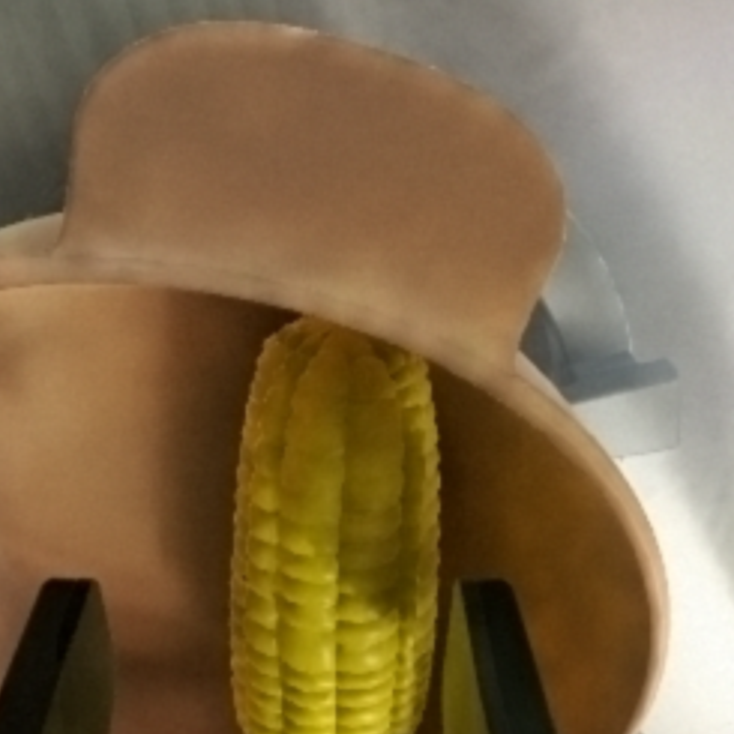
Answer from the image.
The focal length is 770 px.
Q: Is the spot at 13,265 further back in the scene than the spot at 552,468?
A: No.
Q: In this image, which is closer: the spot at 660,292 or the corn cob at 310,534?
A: The corn cob at 310,534.
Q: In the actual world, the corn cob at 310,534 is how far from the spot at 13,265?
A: 5.0 centimeters.
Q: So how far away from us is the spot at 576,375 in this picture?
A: 13.7 centimeters.
